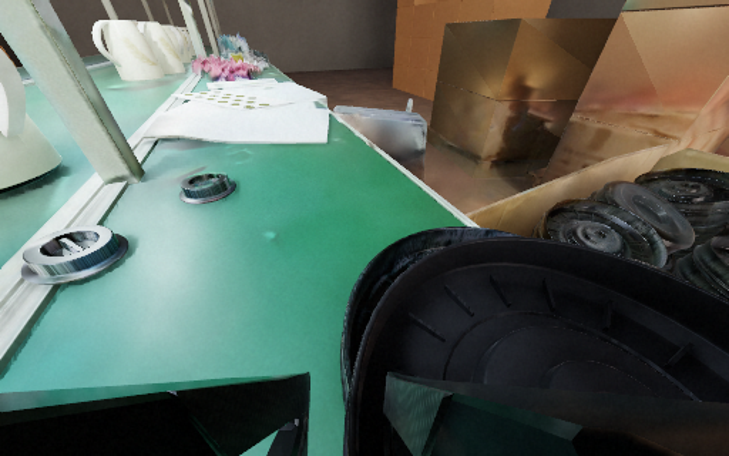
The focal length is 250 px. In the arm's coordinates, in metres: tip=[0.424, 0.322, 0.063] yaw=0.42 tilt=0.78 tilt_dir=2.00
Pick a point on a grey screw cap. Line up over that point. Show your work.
Grey screw cap: at (87, 258)
Where the gripper would land: (352, 446)
Error right in the picture: about -0.198 m
Error up in the picture: about 0.103 m
Picture right, in the arm's axes = (cos(yaw), sin(yaw)) = (cos(0.42), sin(0.42)) = (0.913, 0.408)
Picture up, in the arm's axes = (-sin(yaw), cos(yaw)) = (-0.408, 0.913)
Move = error right * picture right + error up * picture up = -0.198 * (0.913, 0.408) + 0.103 * (-0.408, 0.913) = (-0.223, 0.013) m
New position = tip + move = (0.424, 0.322) + (-0.223, 0.013) = (0.201, 0.335) m
Length of the move = sqrt((-0.223)^2 + 0.013^2) = 0.223 m
Lined up already (within 0.02 m)? 0.223 >= 0.02, so no
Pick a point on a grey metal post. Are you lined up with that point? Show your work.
Grey metal post: at (83, 116)
Where the gripper would land: (352, 446)
Error right in the picture: about -0.282 m
Error up in the picture: about 0.242 m
Picture right, in the arm's axes = (cos(yaw), sin(yaw)) = (cos(0.42), sin(0.42)) = (0.913, 0.408)
Picture up, in the arm's axes = (-sin(yaw), cos(yaw)) = (-0.408, 0.913)
Move = error right * picture right + error up * picture up = -0.282 * (0.913, 0.408) + 0.242 * (-0.408, 0.913) = (-0.356, 0.106) m
New position = tip + move = (0.424, 0.322) + (-0.356, 0.106) = (0.068, 0.428) m
Length of the move = sqrt((-0.356)^2 + 0.106^2) = 0.371 m
Lined up (within 0.02 m)? 0.371 >= 0.02, so no
